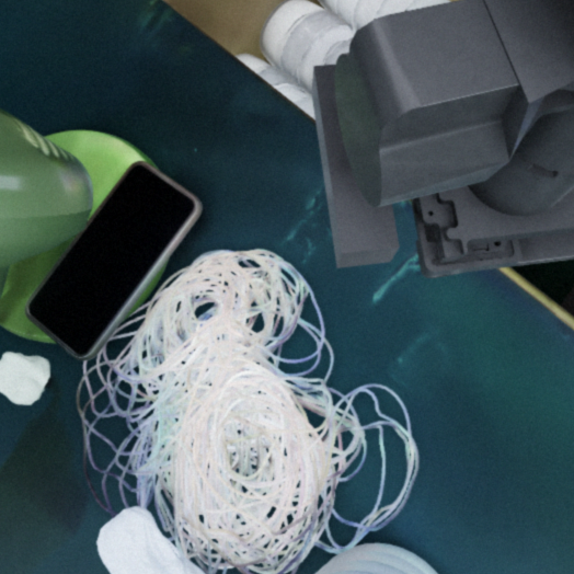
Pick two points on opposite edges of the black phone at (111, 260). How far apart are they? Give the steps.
Actual size ≈ 16.9 cm
Opposite edges: (52, 340), (172, 179)
Size in the image = √((172 − 52)² + (340 − 179)²) = 201 px
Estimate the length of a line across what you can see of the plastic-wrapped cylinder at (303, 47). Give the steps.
Actual size ≈ 11.2 cm
Opposite edges: (283, 71), (334, 12)
Size in the image = √((334 − 283)² + (71 − 12)²) = 78 px
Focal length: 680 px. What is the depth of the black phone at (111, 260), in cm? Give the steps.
Depth = focal length × actual size ÷ size in the image = 680 × 16.9 ÷ 201 = 57.2 cm
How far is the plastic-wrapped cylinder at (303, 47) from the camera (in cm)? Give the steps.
Depth = focal length × actual size ÷ size in the image = 680 × 11.2 ÷ 78 = 97.6 cm
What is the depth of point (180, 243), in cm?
60.9
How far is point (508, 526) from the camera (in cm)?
49.9
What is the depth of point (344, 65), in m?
0.243
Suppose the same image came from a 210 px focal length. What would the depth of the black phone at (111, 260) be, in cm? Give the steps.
Depth = focal length × actual size ÷ size in the image = 210 × 16.9 ÷ 201 = 17.7 cm
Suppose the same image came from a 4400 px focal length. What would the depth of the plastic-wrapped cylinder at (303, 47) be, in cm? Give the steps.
Depth = focal length × actual size ÷ size in the image = 4400 × 11.2 ÷ 78 = 631.8 cm
